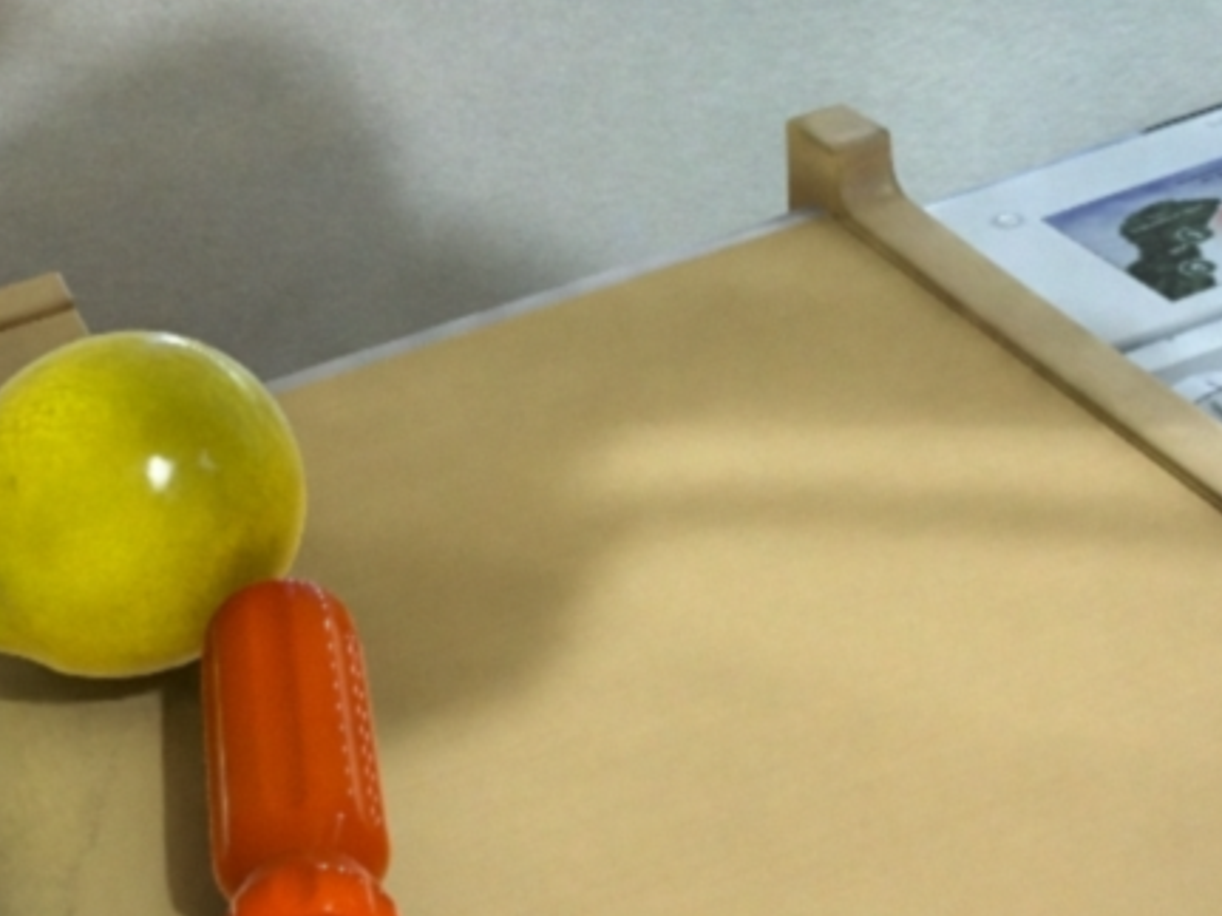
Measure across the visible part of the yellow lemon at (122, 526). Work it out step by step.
Physical size: about 6.7 cm
Edges: (111, 677), (138, 331)
Size in the image = sqrt((138 - 111)^2 + (677 - 331)^2) = 347 px
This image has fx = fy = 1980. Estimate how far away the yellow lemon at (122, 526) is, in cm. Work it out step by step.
Distance = focal length * physical size / size in the image = 1980 * 6.7 / 347 = 38.2 cm
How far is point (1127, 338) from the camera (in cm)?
65.8
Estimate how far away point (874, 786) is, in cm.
39.5
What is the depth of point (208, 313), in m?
0.675
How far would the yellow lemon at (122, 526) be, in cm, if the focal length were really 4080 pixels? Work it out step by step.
Distance = focal length * physical size / size in the image = 4080 * 6.7 / 347 = 78.8 cm
